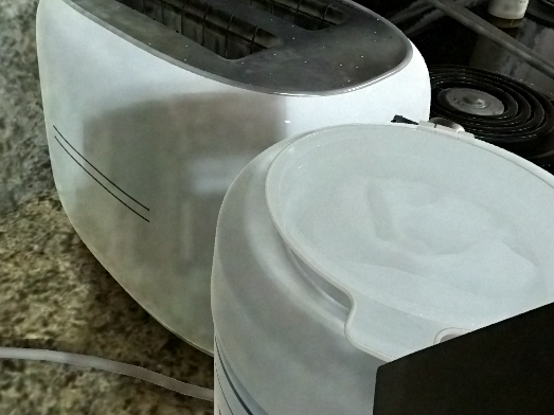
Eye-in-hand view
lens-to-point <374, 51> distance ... 26.7 centimeters
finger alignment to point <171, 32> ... Left 2.2 centimeters / up 5.9 centimeters
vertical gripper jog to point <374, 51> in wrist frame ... Up 5.0 centimeters
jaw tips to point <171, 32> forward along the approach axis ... 20.3 centimeters
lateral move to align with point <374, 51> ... Right 8.2 centimeters
